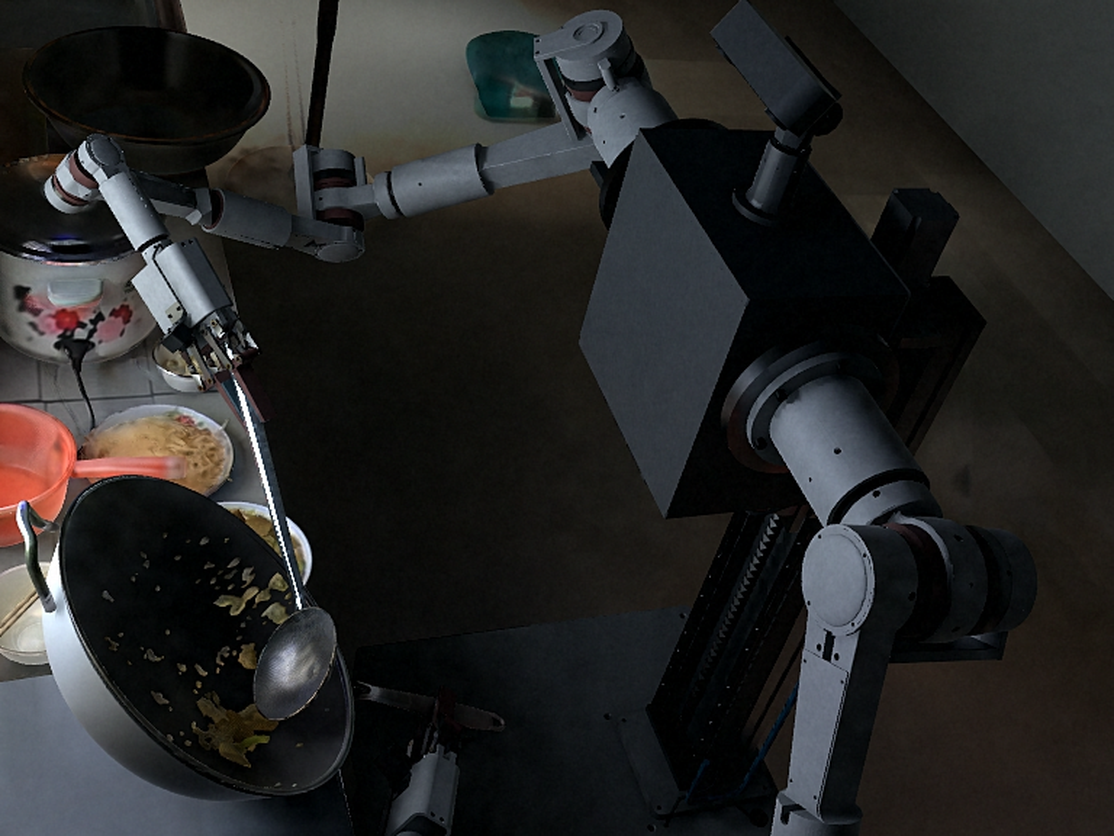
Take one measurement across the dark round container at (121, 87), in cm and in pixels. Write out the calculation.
Actual size ≈ 38.6 cm
Opposite edges: (30, 57), (247, 129)
Apparent size = √((247 - 30)² + (129 - 57)²) = 229 px
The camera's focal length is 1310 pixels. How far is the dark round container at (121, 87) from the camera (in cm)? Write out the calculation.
Depth = focal length · actual size / apparent size = 1310 · 38.6 / 229 = 220.8 cm
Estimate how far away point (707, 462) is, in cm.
123.4
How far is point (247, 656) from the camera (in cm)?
137.6
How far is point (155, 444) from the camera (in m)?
1.669
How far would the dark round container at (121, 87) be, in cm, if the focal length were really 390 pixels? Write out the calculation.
Depth = focal length · actual size / apparent size = 390 · 38.6 / 229 = 65.7 cm
